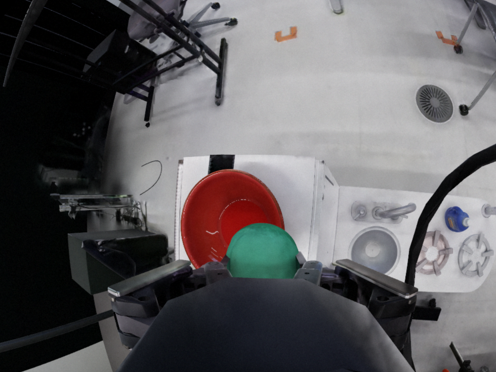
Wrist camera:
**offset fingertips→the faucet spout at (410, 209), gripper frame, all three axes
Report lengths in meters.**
0.324 m right, 0.028 m up, 0.250 m forward.

